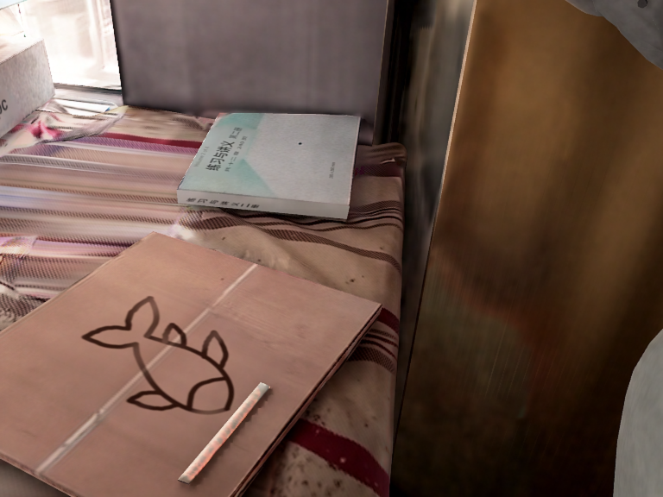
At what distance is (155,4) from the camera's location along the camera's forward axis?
2.085 ft

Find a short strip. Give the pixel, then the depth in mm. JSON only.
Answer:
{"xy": [188, 477], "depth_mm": 280}

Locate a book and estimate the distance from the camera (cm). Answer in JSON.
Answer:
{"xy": [257, 166], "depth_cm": 53.5}

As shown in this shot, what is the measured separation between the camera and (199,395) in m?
0.325

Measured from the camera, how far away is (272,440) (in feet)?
0.996

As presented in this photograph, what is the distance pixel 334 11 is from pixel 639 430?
50.7 cm

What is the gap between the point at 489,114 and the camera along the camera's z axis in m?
0.497

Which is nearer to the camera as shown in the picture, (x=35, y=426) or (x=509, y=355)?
(x=35, y=426)

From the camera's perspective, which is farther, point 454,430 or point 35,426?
point 454,430

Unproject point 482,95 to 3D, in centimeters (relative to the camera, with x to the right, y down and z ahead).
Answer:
(12.3, -12.5, 48.9)

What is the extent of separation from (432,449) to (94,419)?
1.678 ft

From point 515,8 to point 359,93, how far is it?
0.203 m

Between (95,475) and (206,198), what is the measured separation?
266mm

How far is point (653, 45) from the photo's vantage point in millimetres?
320

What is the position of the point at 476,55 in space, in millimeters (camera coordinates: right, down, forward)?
(115, -152, 472)

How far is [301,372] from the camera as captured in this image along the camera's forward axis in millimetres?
345

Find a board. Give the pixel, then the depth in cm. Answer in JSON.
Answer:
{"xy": [181, 311], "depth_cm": 38.3}

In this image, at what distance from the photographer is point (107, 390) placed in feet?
1.065

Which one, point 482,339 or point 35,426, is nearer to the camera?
point 35,426

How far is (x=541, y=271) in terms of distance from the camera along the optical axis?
0.574 meters
